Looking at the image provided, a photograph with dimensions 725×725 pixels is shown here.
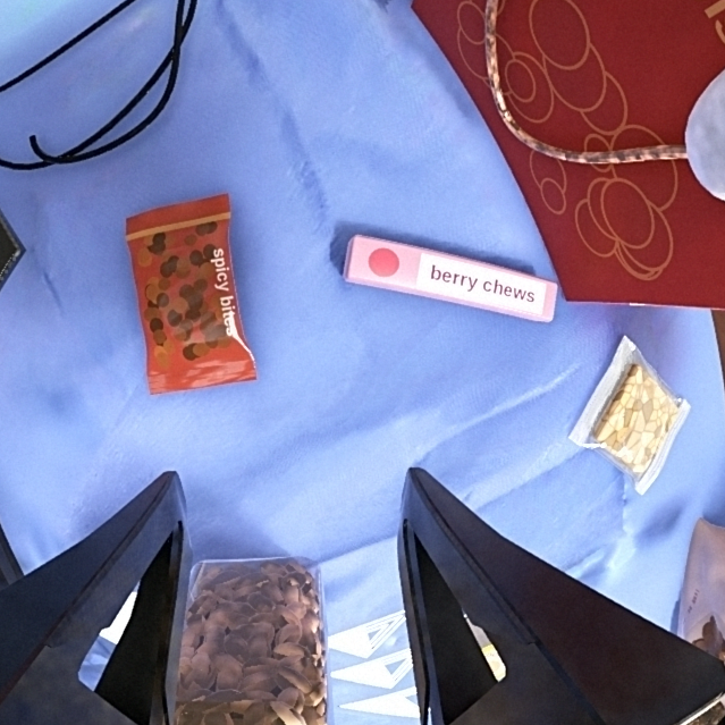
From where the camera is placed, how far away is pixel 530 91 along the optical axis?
0.155m

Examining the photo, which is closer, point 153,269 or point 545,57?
point 545,57

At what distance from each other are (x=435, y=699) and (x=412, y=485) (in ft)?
0.161

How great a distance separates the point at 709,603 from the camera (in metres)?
0.242

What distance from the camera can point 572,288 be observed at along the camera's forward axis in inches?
8.31

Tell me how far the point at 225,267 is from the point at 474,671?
179mm

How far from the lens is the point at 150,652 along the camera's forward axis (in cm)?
6.7

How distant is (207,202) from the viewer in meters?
0.187

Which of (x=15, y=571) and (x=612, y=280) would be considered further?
(x=15, y=571)

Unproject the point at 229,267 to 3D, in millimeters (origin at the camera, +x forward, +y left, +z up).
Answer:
(187, 60, 44)

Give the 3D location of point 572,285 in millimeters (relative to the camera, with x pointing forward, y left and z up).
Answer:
(210, -113, 40)

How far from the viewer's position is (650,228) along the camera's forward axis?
136 mm

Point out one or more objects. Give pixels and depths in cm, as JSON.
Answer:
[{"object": "pink box", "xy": [419, 262], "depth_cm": 19.1}, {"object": "red snack packet", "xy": [178, 266], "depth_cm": 18.2}, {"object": "clear snack packet", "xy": [651, 422], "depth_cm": 23.1}, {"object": "black cable", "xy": [36, 151], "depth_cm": 16.4}]

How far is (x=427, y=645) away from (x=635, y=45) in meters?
0.178

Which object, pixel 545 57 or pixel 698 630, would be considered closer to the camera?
pixel 545 57

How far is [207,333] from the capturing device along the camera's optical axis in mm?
189

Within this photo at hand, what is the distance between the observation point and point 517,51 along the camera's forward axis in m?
0.145

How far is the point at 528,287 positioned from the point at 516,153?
7.0 cm
